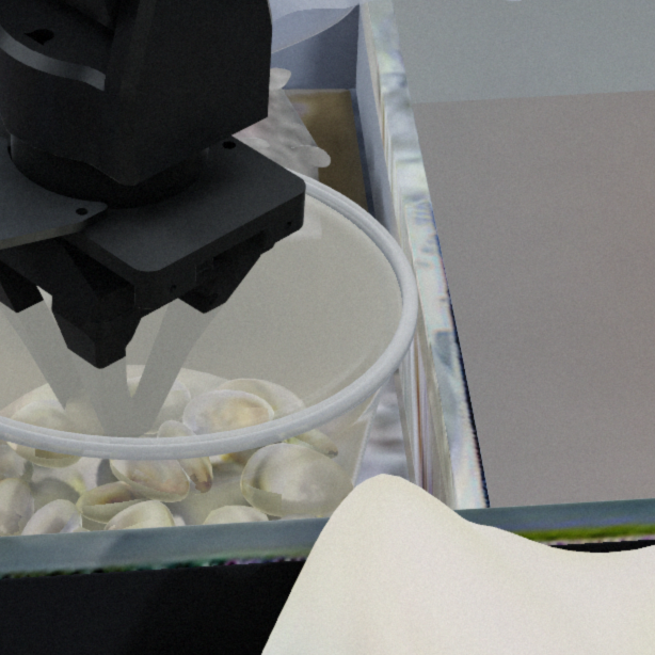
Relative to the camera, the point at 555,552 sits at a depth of 69.5 cm.
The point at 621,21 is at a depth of 240.9 cm.
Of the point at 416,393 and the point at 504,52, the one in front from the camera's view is the point at 416,393.
